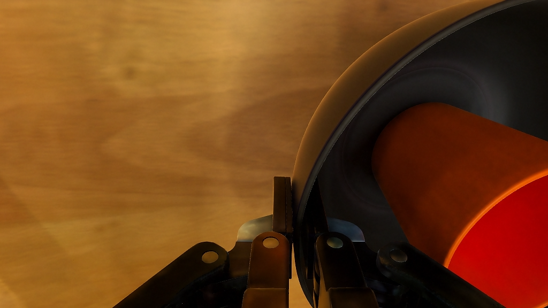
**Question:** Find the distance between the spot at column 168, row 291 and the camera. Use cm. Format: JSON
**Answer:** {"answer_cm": 10.5}

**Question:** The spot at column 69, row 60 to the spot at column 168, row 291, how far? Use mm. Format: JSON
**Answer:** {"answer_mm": 143}

